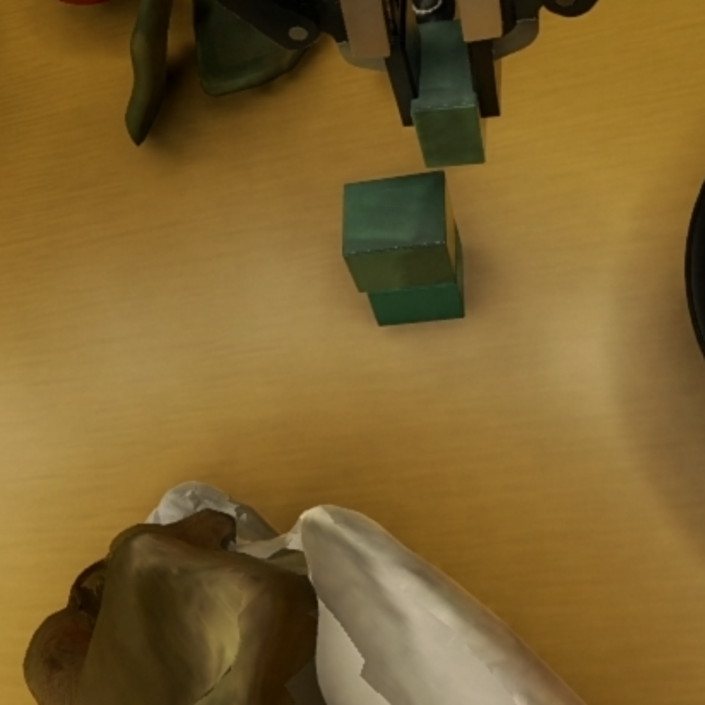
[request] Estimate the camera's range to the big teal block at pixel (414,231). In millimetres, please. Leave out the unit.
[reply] 352
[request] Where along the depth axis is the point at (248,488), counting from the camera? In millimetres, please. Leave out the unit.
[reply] 386
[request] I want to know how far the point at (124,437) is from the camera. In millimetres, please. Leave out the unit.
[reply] 409
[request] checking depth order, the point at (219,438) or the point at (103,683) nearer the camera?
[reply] point at (103,683)
